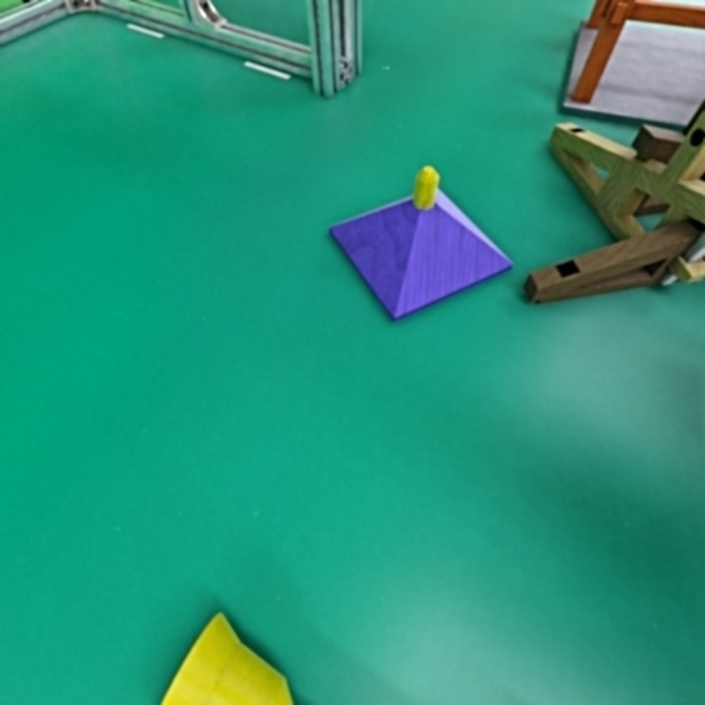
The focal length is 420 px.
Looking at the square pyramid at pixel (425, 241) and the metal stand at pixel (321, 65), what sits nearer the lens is the square pyramid.
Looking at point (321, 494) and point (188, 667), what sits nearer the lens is point (188, 667).
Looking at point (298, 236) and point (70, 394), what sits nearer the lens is point (70, 394).
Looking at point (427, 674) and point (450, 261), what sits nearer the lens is point (427, 674).
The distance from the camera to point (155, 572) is 0.202 m.
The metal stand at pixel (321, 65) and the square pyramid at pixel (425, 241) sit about 0.257 m from each other.
